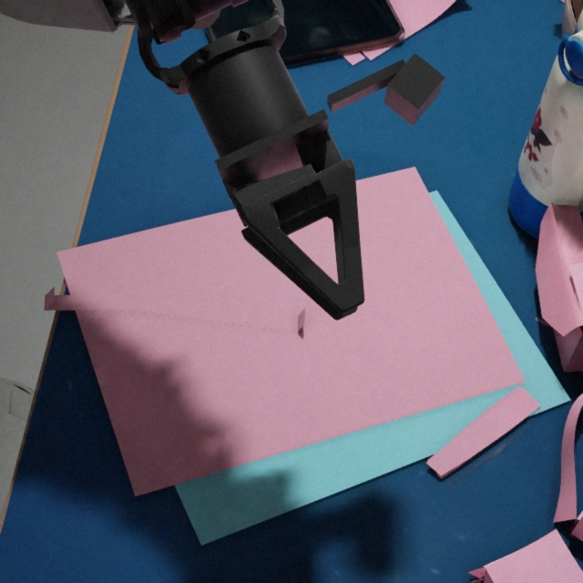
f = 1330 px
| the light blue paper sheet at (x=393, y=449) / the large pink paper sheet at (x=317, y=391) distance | 3 inches |
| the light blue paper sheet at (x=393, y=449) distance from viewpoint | 37 inches |
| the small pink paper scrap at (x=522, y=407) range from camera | 38 inches |
